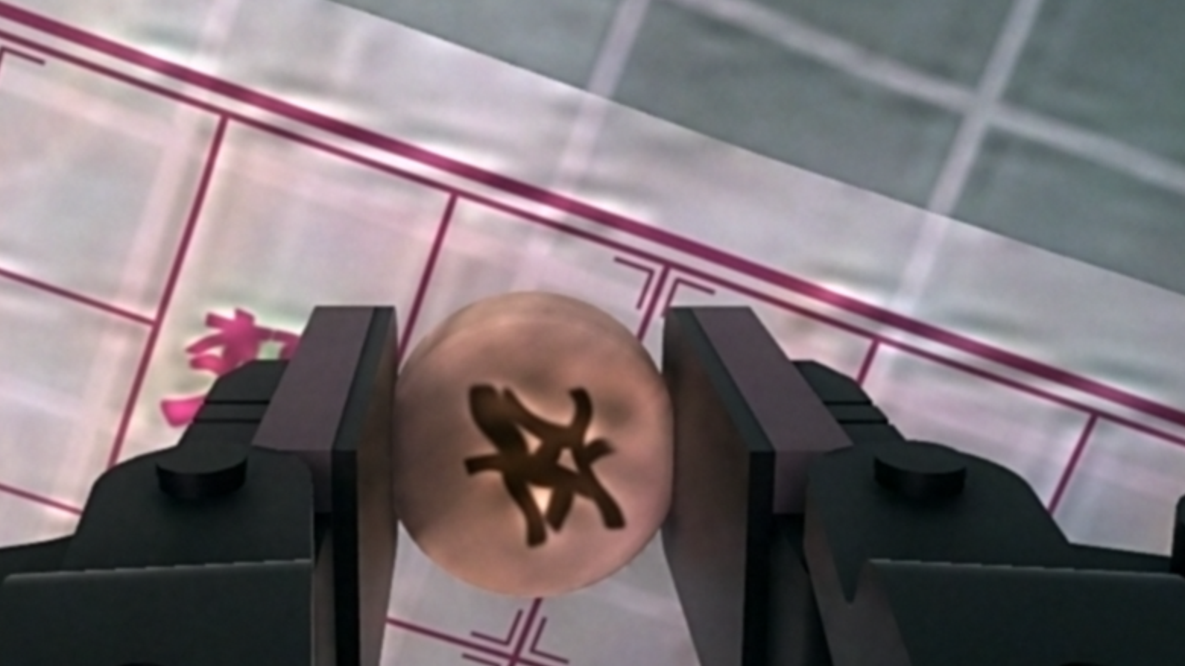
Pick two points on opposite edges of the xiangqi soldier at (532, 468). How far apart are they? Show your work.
True size ≈ 2.6 cm
Edges: (532, 290), (532, 597)
Apparent size = 597 - 290 = 307 px
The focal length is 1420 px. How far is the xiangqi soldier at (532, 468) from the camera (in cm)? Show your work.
Depth = focal length · true size / apparent size = 1420 · 2.6 / 307 = 12.0 cm
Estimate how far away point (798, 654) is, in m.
0.080
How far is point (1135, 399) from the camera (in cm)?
18.8
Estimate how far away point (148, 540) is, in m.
0.071
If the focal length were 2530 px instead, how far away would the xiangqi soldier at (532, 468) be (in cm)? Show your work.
Depth = focal length · true size / apparent size = 2530 · 2.6 / 307 = 21.4 cm
